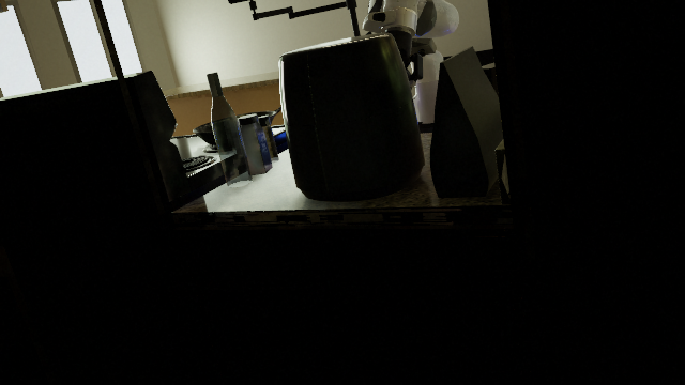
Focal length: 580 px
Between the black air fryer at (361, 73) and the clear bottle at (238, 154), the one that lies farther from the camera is the clear bottle.
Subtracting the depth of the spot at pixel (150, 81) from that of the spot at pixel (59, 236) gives 0.30 meters.
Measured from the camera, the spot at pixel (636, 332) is 1.01 meters away.
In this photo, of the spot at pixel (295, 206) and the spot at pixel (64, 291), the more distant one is the spot at pixel (64, 291).
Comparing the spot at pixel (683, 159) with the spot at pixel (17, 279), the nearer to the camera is the spot at pixel (683, 159).
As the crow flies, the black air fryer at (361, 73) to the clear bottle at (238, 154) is 0.50 meters.
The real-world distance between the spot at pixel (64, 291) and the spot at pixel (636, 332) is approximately 1.54 meters.
